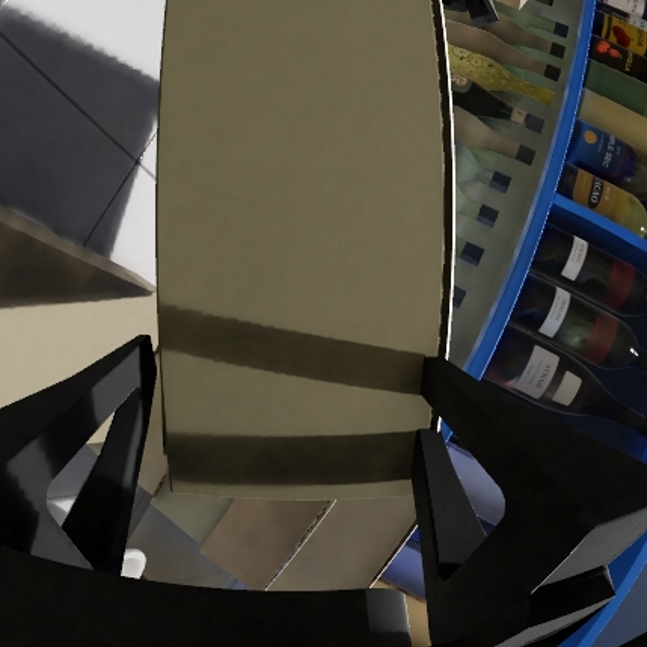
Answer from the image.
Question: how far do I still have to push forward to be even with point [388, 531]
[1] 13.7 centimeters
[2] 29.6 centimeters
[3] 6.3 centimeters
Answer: [3]

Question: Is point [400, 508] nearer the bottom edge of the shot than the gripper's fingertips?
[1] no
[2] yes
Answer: [2]

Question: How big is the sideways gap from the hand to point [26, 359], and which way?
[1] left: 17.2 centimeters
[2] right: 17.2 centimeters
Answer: [1]

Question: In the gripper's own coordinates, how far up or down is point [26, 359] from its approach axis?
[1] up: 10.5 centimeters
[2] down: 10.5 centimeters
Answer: [2]

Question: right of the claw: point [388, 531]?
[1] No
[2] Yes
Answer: [2]

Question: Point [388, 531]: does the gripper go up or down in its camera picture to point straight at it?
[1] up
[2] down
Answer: [2]

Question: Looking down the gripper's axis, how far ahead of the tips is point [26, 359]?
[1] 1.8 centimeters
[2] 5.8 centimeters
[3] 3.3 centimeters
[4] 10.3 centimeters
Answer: [4]

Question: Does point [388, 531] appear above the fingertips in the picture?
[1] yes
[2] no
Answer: [2]

